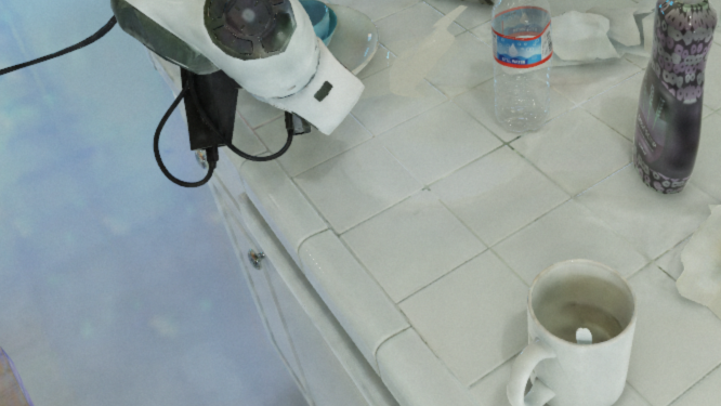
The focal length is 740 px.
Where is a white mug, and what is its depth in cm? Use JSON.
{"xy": [601, 298], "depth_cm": 61.7}
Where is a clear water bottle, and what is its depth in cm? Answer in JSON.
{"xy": [526, 47], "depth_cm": 79.0}
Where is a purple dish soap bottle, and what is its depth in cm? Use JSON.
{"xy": [679, 55], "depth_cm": 67.3}
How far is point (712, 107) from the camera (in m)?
0.881
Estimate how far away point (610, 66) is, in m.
0.959
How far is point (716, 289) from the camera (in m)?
0.684
